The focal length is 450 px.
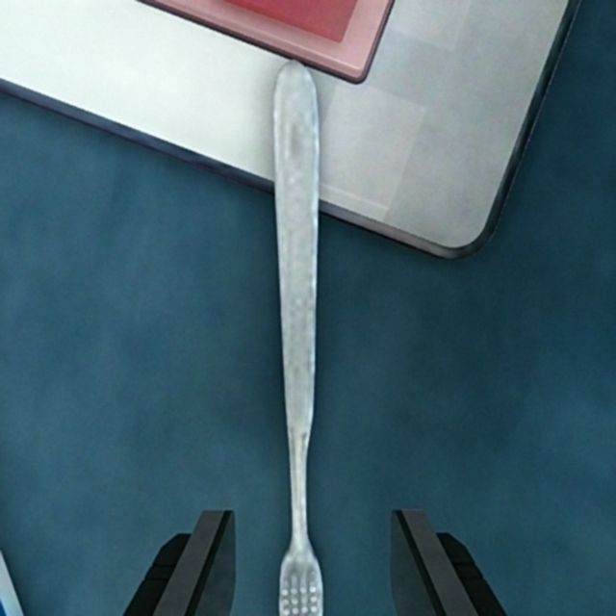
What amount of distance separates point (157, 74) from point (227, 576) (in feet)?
0.48

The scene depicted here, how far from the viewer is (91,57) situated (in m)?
0.14

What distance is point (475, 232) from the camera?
14.7cm

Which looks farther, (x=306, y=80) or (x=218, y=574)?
(x=306, y=80)

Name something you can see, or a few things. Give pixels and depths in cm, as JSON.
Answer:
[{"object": "white toothbrush", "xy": [293, 208], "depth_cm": 14.1}]

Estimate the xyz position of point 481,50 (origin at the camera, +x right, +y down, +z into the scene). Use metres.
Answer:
(0.056, -0.084, 0.145)

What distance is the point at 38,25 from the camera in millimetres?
145

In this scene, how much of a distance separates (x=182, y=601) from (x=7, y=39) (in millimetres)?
171

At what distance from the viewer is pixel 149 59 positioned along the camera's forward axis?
5.71 inches

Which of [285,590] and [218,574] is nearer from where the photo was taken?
[218,574]

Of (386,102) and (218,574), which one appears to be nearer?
(218,574)

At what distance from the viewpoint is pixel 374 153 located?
0.15 meters

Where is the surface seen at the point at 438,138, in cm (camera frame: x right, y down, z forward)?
(4.3, -5.6, 14.6)

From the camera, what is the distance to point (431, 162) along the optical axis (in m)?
0.15

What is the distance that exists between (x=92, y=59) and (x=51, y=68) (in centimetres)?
1.4

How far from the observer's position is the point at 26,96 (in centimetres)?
14.5

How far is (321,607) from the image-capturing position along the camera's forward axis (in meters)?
0.15

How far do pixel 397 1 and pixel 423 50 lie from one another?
0.02 meters
